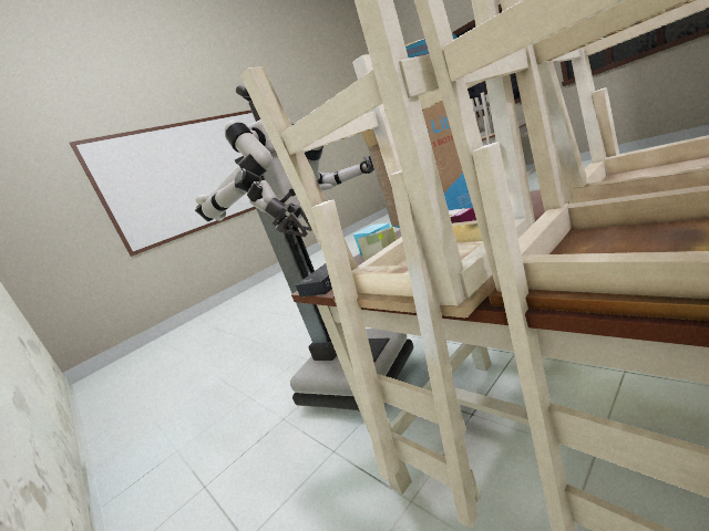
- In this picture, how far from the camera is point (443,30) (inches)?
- 18.5in.
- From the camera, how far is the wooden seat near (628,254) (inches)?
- 17.5in.
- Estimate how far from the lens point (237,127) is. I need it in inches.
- 52.0in.
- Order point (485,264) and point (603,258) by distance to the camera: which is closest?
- Point (603,258).
